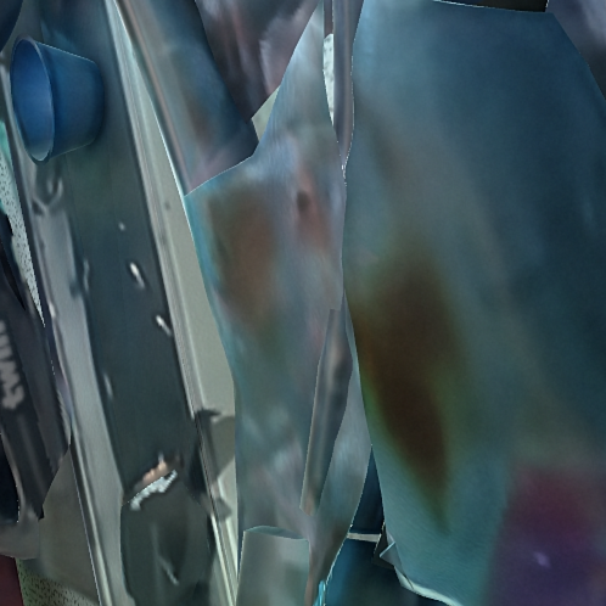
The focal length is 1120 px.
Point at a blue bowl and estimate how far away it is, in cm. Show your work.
Location: (48, 118)
Edges: (51, 46), (65, 153)
Size in the image = sqrt((65 - 51)**2 + (153 - 46)**2) = 108 px
True size ~ 16.6 cm
Distance from the camera = focal length * true size / size in the image = 1120 * 16.6 / 108 = 172.1 cm
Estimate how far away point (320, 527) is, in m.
0.234
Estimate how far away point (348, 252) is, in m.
0.205
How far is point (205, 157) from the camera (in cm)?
29.4
